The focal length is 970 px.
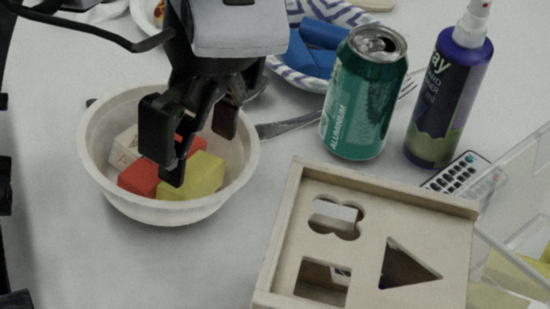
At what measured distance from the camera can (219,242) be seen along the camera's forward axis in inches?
32.50

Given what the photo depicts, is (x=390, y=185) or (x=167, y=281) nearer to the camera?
(x=390, y=185)

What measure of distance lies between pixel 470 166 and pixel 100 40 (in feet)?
1.291

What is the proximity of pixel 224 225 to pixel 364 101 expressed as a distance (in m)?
0.167

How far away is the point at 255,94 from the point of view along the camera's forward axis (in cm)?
94.2

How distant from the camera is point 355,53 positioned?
84.2cm

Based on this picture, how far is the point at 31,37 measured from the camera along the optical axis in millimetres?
980

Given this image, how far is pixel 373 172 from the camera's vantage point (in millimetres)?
914

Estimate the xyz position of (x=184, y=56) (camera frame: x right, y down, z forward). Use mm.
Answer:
(-65, -71, 698)

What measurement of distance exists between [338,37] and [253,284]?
1.048 ft

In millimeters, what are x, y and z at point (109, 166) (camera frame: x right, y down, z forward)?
(-146, 10, 854)

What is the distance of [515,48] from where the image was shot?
108.9 cm

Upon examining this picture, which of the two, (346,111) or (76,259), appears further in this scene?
(346,111)

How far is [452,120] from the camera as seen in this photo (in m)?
0.878

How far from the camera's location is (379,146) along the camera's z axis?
0.911 meters

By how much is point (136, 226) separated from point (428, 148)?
28.2cm

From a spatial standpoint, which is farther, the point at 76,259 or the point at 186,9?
the point at 76,259
